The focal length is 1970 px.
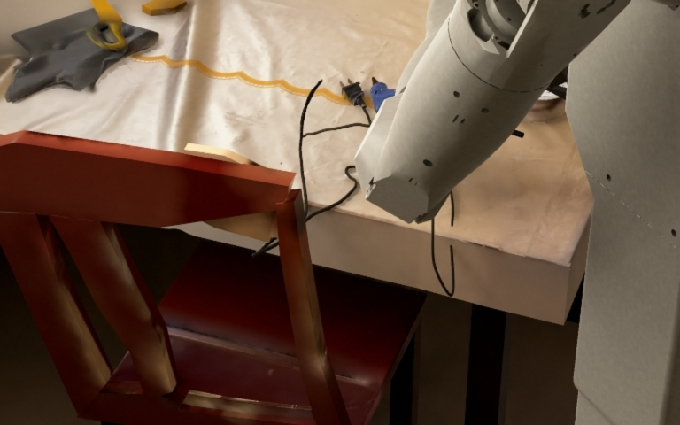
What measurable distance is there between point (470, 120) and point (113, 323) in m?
0.840

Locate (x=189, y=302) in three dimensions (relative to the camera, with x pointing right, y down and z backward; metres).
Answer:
(-0.219, 0.131, -2.887)

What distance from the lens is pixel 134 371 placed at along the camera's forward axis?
277.0cm

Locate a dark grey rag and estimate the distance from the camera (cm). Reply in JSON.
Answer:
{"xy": [73, 49], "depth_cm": 288.0}

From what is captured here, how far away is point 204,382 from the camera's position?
2752 mm

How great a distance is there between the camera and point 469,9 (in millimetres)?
1774

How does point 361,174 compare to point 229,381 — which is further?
point 229,381

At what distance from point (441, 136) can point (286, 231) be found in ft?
1.394

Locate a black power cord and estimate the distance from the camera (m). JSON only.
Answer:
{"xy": [304, 111], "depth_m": 2.673}

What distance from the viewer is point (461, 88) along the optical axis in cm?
182.0

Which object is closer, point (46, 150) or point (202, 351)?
point (46, 150)

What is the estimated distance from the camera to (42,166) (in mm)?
2356

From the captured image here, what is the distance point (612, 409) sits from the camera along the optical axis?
7.074ft

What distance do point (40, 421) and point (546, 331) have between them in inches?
36.71

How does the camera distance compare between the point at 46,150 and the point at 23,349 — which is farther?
the point at 23,349

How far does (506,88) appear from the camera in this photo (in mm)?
1798

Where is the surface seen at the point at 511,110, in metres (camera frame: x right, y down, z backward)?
(0.159, -0.095, -1.833)

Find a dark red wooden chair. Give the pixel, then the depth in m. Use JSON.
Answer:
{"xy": [262, 359], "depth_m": 2.790}

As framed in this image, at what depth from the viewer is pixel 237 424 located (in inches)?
102.48

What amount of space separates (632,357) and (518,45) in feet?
1.591
